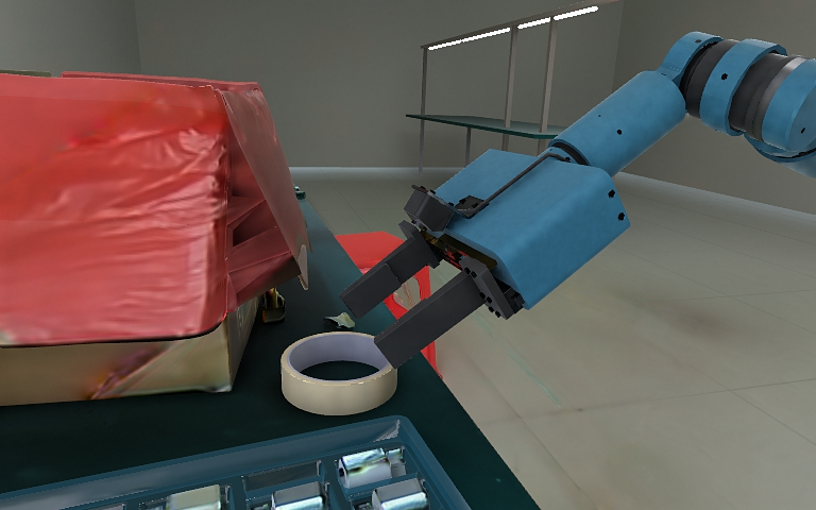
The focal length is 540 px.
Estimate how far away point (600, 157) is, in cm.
36.6
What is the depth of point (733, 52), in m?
0.358
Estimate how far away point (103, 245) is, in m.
0.316
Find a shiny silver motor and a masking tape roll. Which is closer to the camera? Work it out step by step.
Shiny silver motor: pixel (358, 470), depth: about 29.7 cm
Masking tape roll: pixel (337, 349), depth: about 45.1 cm
Comparison: 29.7 < 45.1
Answer: shiny silver motor
